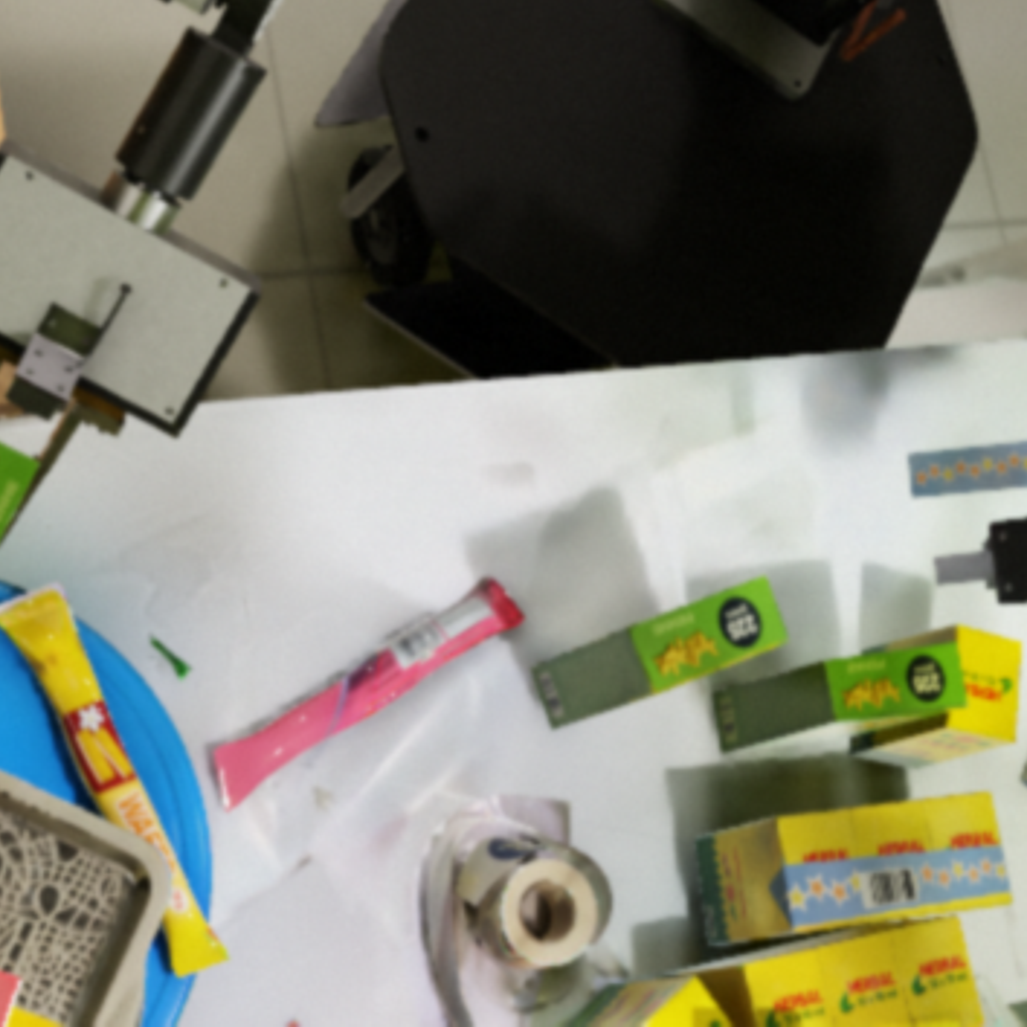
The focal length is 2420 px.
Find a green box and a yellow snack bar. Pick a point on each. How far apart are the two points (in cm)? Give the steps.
Green box: pixel (819, 709), depth ~ 139.2 cm
Yellow snack bar: pixel (47, 622), depth ~ 128.7 cm
Gap across the image ~ 42.6 cm
Depth gap = 139.2 - 128.7 = 10.5 cm
Total distance = sqrt(gap across the image**2 + depth gap**2) = sqrt(42.6**2 + 10.5**2) = 43.9 cm
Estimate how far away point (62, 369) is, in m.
1.142
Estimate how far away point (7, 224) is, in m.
1.140
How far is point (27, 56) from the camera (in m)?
2.245
